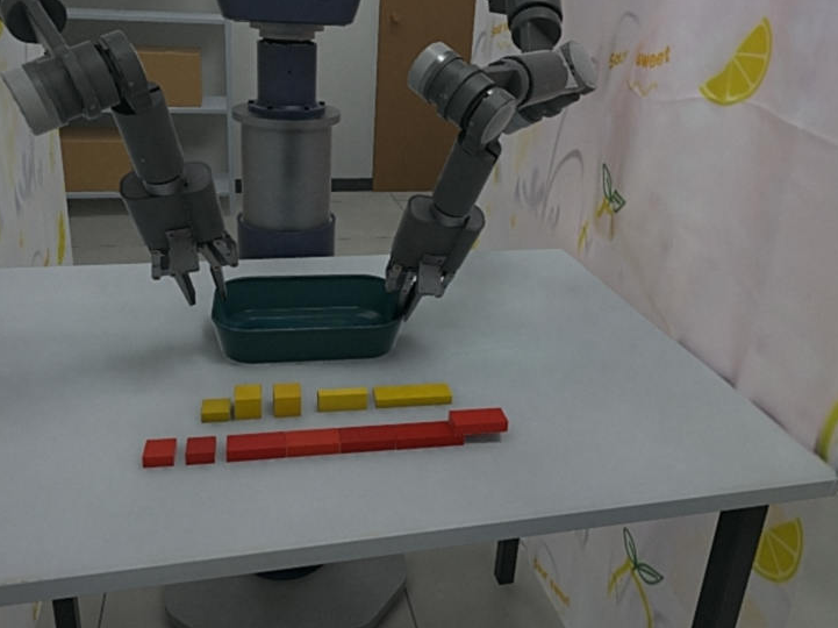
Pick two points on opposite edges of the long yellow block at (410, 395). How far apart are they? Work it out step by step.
Physical size ≈ 9.2 cm
Edges: (373, 398), (452, 393)
Size in the image = √((452 − 373)² + (398 − 393)²) = 79 px
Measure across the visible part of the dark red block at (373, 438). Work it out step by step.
Physical size ≈ 5.7 cm
Edges: (339, 440), (394, 437)
Size in the image = √((394 − 339)² + (440 − 437)²) = 55 px
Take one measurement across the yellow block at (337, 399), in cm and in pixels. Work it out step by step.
Physical size ≈ 5.7 cm
Edges: (317, 401), (368, 398)
Size in the image = √((368 − 317)² + (401 − 398)²) = 51 px
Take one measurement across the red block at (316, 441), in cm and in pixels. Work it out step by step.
Physical size ≈ 5.5 cm
Edges: (286, 444), (340, 440)
Size in the image = √((340 − 286)² + (444 − 440)²) = 54 px
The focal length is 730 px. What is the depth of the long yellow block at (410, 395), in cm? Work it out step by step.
Distance from the camera = focal length × physical size / size in the image = 730 × 9.2 / 79 = 85.0 cm
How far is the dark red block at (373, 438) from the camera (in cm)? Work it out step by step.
Distance from the camera = focal length × physical size / size in the image = 730 × 5.7 / 55 = 75.7 cm
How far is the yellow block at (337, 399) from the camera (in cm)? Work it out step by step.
Distance from the camera = focal length × physical size / size in the image = 730 × 5.7 / 51 = 81.6 cm
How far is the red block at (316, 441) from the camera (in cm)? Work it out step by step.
Distance from the camera = focal length × physical size / size in the image = 730 × 5.5 / 54 = 74.4 cm
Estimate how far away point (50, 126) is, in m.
0.594
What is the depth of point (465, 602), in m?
1.495
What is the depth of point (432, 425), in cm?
77.9
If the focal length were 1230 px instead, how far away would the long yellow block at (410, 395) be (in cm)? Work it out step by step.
Distance from the camera = focal length × physical size / size in the image = 1230 × 9.2 / 79 = 143.2 cm
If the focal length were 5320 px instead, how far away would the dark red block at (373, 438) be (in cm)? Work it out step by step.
Distance from the camera = focal length × physical size / size in the image = 5320 × 5.7 / 55 = 551.3 cm
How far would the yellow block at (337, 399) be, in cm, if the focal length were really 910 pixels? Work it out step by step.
Distance from the camera = focal length × physical size / size in the image = 910 × 5.7 / 51 = 101.7 cm
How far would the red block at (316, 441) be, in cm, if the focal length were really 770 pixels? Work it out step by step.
Distance from the camera = focal length × physical size / size in the image = 770 × 5.5 / 54 = 78.4 cm
